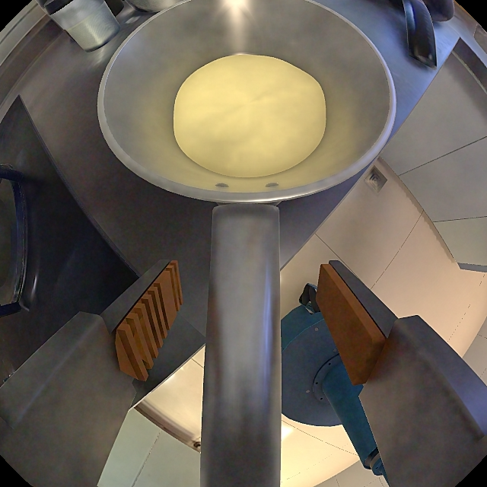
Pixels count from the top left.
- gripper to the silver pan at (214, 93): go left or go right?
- left
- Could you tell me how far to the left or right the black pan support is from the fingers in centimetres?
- left 27.4 centimetres
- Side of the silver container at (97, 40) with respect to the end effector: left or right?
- left
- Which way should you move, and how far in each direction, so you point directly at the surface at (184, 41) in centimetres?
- left 5.2 centimetres and up 15.0 centimetres
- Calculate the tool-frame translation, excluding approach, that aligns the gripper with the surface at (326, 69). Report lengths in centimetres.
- right 5.9 centimetres and up 12.4 centimetres
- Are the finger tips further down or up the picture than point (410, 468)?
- up
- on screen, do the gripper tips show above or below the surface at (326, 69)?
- below
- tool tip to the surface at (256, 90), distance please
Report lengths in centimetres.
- 15.2 centimetres
